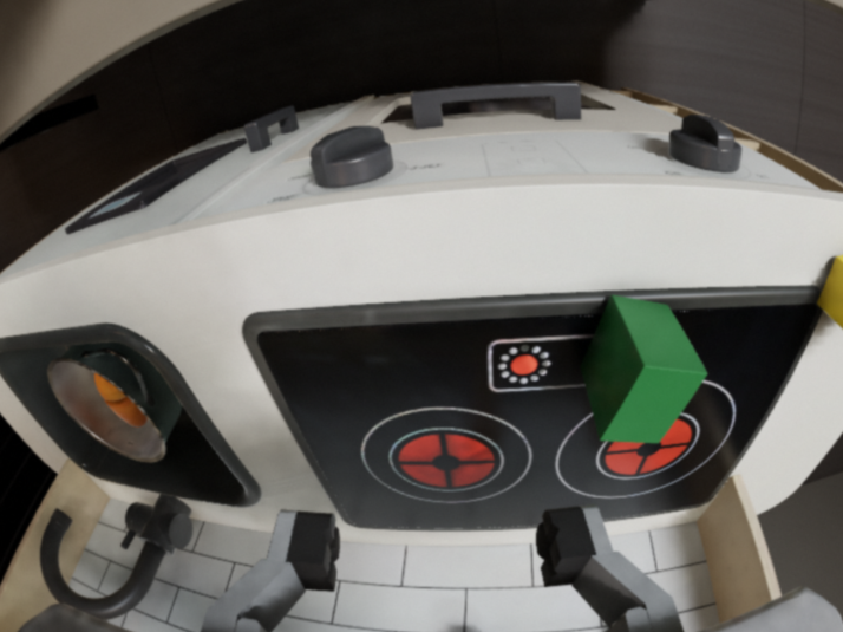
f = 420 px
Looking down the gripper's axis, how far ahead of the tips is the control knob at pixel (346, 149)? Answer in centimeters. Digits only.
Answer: 12.8
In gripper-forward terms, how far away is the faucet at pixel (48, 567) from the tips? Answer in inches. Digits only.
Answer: 0.6
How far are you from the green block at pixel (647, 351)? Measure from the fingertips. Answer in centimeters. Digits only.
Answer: 8.1
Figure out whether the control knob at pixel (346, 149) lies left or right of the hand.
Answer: left
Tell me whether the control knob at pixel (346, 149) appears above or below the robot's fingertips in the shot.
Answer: above
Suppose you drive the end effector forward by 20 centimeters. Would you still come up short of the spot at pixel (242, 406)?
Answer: no
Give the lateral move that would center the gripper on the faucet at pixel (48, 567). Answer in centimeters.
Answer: 32.6 left
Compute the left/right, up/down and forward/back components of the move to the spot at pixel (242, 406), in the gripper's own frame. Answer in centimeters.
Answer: 10.0 left, 4.2 down, 9.3 forward
